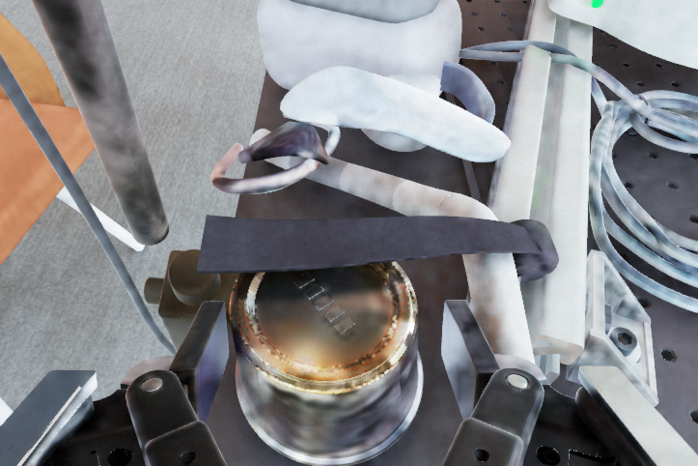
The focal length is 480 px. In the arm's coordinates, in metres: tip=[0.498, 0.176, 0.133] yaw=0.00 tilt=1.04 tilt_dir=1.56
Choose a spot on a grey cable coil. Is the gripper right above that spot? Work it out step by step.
Grey cable coil: pixel (684, 120)
Going straight down, the gripper lands at: (332, 376)
Error right in the image: about 0.204 m
Error up in the image: about 0.139 m
Image right, in the arm's axes = (cos(yaw), sin(yaw)) = (cos(0.00), sin(0.00)) = (1.000, 0.000)
Image up, in the arm's axes = (-sin(yaw), cos(yaw)) = (0.000, 1.000)
Move = error right * image right + error up * image up = 0.204 * (1.000, 0.000) + 0.139 * (0.000, 1.000) = (0.204, 0.139) m
Target = tip + move = (0.498, 0.176) + (0.204, 0.139) = (0.702, 0.315) m
Distance to move = sqrt(0.204^2 + 0.139^2) = 0.247 m
Lined up (within 0.02 m)? 0.247 >= 0.02, so no
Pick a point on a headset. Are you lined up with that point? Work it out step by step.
Headset: pixel (329, 37)
Going straight down, the gripper lands at: (332, 376)
Error right in the image: about -0.004 m
Error up in the image: about 0.181 m
Image right, in the arm's axes = (cos(yaw), sin(yaw)) = (cos(0.00), sin(0.00)) = (1.000, 0.000)
Image up, in the arm's axes = (-sin(yaw), cos(yaw)) = (0.000, 1.000)
Move = error right * image right + error up * image up = -0.004 * (1.000, 0.000) + 0.181 * (0.000, 1.000) = (-0.004, 0.181) m
Target = tip + move = (0.498, 0.176) + (-0.004, 0.181) = (0.494, 0.357) m
Distance to move = sqrt((-0.004)^2 + 0.181^2) = 0.181 m
Lined up (within 0.02 m)? 0.181 >= 0.02, so no
